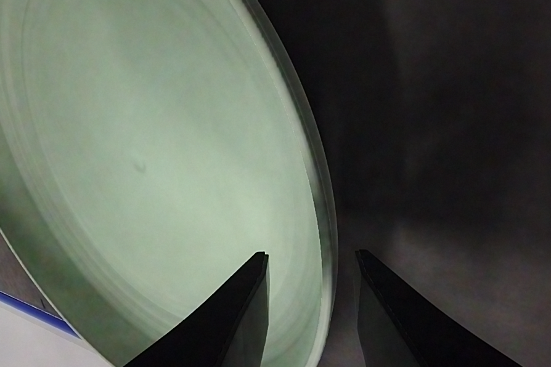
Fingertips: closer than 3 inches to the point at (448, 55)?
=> yes
